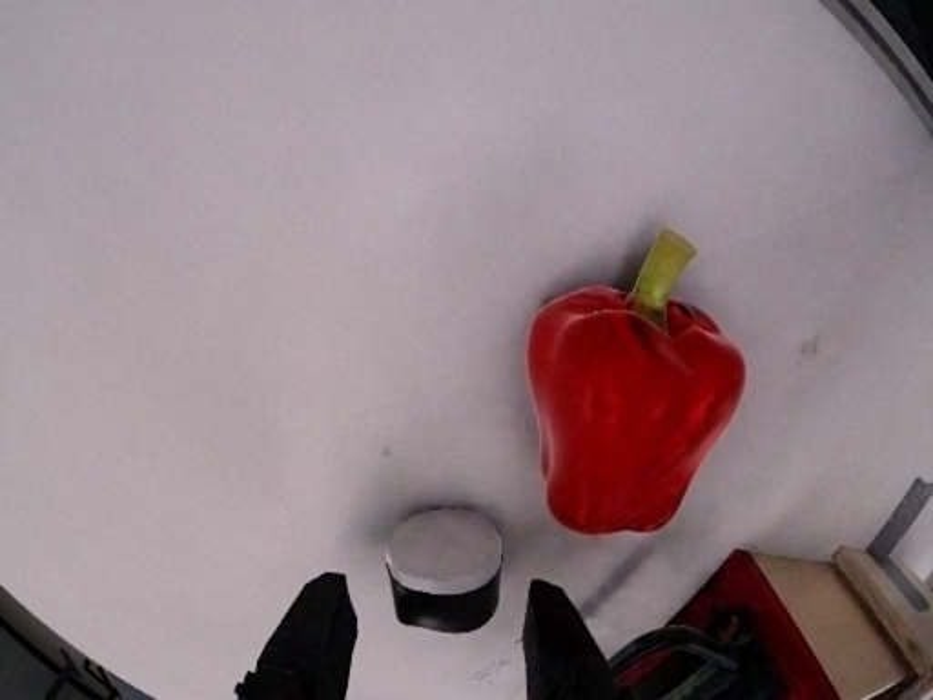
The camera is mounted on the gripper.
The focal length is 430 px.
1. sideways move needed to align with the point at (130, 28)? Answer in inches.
4.1in to the left, more or less.
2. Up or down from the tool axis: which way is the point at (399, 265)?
It's up in the gripper's frame.
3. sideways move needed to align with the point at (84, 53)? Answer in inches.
5.1in to the left, more or less.
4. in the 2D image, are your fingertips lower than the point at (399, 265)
Yes.
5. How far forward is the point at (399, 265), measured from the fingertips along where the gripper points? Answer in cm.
Looks like 3.2cm.
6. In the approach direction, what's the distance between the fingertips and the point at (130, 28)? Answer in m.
Approximately 0.032m.
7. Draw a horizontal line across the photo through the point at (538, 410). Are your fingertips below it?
Yes.
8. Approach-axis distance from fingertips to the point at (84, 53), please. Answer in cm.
3.2cm from the fingertips.
